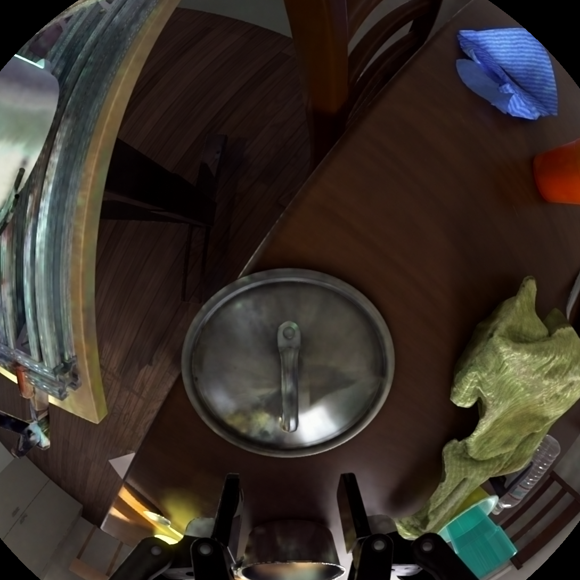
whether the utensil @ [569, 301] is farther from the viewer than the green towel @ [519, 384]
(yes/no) yes
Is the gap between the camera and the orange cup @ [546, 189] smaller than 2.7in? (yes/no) no
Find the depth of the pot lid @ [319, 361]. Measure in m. 0.201m
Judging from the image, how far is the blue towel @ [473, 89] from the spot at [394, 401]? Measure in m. 0.347m
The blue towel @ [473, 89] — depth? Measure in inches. 6.3in
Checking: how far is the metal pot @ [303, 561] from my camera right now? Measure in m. 0.173m
